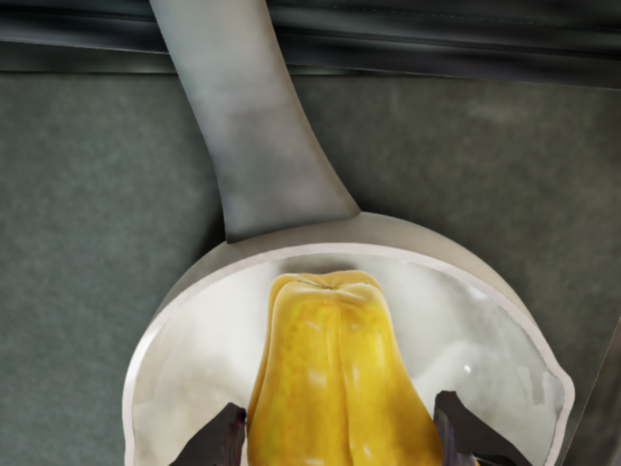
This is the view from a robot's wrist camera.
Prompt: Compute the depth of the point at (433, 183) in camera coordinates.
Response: 142 mm.

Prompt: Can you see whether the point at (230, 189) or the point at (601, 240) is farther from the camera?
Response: The point at (601, 240).

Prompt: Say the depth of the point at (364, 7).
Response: 108 mm.

